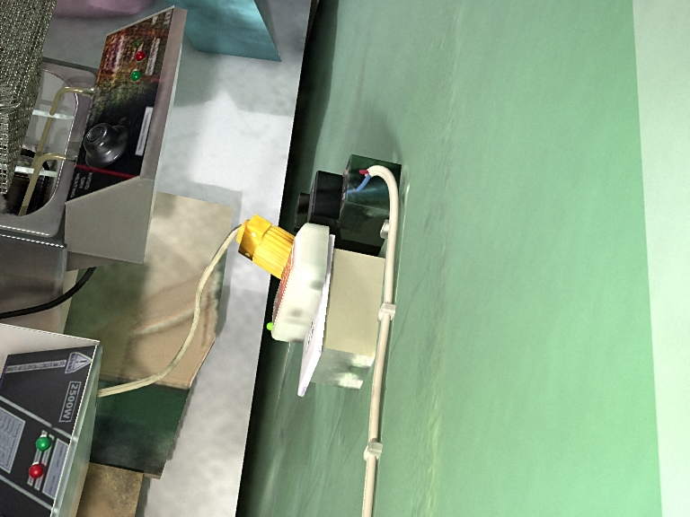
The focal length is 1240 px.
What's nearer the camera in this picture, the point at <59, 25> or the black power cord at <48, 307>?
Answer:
The black power cord at <48, 307>, it seems.
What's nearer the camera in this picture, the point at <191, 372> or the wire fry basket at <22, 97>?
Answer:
The wire fry basket at <22, 97>, it seems.
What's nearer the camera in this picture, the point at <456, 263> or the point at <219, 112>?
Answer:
The point at <456, 263>, it seems.
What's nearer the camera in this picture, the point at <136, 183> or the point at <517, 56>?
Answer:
The point at <517, 56>, it seems.
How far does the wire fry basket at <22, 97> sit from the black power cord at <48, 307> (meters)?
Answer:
My estimate is 0.26 meters.
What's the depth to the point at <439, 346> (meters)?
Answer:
The point at <439, 346> sits about 0.75 meters away.
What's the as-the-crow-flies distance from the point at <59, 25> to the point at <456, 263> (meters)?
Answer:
Estimated: 1.33 meters.
